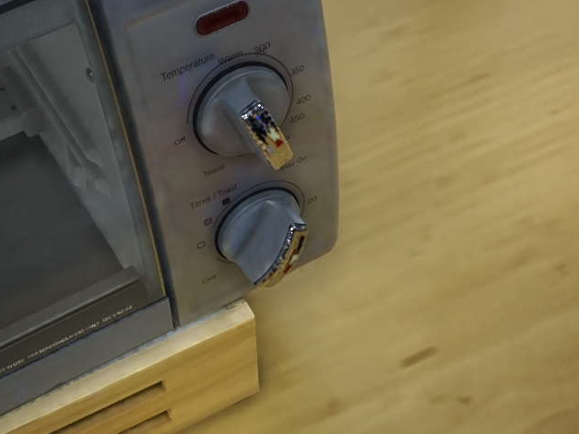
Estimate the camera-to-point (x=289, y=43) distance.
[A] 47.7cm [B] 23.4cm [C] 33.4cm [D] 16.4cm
A
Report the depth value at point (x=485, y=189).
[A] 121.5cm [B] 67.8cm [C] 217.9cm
B
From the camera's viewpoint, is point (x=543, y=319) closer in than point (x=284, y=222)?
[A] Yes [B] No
B
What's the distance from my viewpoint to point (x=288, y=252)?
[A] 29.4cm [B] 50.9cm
B
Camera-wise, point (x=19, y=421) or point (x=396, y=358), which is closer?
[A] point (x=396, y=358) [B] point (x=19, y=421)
B
